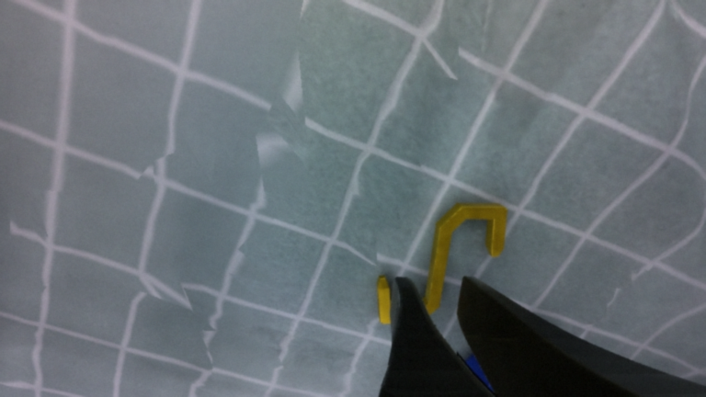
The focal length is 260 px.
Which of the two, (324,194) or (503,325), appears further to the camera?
(324,194)

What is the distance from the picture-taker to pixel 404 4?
97 mm

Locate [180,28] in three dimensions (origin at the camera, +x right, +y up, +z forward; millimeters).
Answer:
(-64, 63, 96)

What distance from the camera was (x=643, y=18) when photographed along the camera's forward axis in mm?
95

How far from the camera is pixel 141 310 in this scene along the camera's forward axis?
12.9cm

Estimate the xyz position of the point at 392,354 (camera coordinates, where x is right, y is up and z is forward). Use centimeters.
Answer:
(1.0, -3.8, 6.3)

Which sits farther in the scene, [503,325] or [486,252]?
[486,252]

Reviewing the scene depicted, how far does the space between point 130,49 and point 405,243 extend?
138 millimetres

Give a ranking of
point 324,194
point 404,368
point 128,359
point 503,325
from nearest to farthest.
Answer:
point 404,368, point 503,325, point 324,194, point 128,359

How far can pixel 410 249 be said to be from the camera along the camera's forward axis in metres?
0.127

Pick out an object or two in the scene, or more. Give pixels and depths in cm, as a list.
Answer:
- hook (468, 209): 11.6 cm

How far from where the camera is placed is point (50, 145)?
10.5cm

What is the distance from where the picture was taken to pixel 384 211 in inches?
4.74

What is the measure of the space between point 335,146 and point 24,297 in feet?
0.547

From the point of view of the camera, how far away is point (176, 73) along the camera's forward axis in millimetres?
100

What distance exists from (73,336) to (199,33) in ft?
0.531

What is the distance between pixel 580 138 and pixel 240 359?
19.9cm

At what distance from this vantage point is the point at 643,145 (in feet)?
0.358
